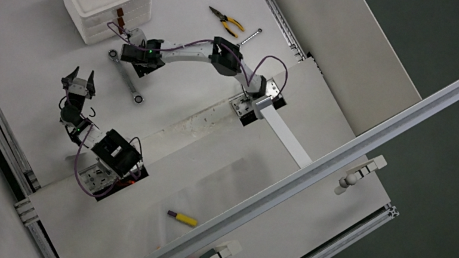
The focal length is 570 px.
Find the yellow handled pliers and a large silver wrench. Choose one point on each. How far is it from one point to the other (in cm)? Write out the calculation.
Yellow handled pliers: at (222, 20), depth ~ 229.1 cm
Large silver wrench: at (127, 80), depth ~ 215.4 cm
Offset in the image plane ~ 43.4 cm
Depth offset = 229.1 - 215.4 = 13.7 cm
Total distance = sqrt(offset in the image plane**2 + depth offset**2) = sqrt(43.4**2 + 13.7**2) = 45.5 cm
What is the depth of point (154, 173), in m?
2.115
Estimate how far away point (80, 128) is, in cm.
186.3
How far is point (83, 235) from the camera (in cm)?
201.2
